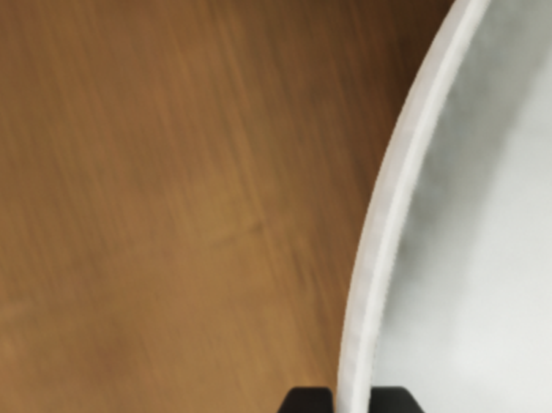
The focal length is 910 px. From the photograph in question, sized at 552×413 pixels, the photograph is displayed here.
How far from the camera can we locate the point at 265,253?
0.147m

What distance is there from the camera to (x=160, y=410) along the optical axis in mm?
144

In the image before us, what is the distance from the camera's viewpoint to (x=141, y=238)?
0.459 feet

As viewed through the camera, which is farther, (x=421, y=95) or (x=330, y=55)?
(x=330, y=55)

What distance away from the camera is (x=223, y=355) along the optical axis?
0.481 ft

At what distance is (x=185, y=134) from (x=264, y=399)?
45mm

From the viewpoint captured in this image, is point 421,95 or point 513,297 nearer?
point 421,95

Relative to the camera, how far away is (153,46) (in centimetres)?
13.7

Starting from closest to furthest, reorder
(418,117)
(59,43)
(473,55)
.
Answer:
1. (418,117)
2. (473,55)
3. (59,43)

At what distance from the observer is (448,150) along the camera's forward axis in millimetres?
101

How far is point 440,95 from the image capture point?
77 mm

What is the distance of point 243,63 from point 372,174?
29mm

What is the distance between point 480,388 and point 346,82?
0.197 feet

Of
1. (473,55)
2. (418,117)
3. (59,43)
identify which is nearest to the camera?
(418,117)

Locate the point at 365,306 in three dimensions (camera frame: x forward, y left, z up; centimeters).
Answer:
(7.8, -0.8, -0.9)

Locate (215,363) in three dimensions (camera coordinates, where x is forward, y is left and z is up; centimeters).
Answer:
(14.6, 1.0, -2.5)

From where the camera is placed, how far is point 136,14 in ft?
0.445

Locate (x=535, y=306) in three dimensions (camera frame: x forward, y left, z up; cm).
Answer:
(10.8, -3.1, -1.2)

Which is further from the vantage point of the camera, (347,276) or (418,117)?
(347,276)

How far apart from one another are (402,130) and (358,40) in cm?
7.1

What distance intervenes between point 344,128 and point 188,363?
4.5 cm

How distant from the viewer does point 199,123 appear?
141 millimetres

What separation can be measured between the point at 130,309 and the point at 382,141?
5.0 cm
